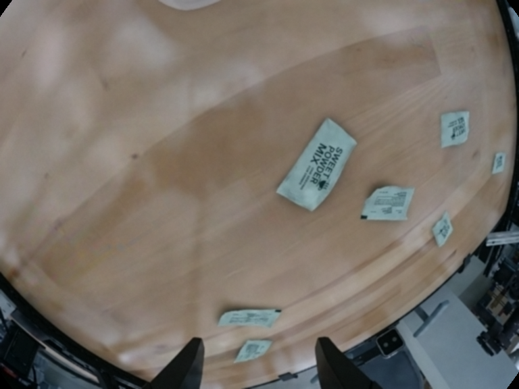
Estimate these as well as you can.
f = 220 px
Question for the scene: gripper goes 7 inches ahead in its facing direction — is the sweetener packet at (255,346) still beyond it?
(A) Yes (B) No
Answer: (B) No
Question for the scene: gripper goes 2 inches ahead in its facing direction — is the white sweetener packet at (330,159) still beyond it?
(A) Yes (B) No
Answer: (A) Yes
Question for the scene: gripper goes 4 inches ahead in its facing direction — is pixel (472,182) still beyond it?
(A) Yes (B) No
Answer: (A) Yes
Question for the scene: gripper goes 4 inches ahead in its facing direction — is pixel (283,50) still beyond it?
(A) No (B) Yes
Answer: (A) No
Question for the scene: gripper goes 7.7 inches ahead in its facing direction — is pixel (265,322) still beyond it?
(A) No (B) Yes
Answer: (A) No
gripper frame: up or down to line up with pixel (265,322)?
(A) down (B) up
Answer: (A) down
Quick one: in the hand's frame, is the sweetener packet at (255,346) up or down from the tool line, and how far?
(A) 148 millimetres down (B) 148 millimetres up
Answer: (A) 148 millimetres down
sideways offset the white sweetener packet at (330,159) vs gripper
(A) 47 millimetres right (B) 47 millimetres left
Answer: (A) 47 millimetres right
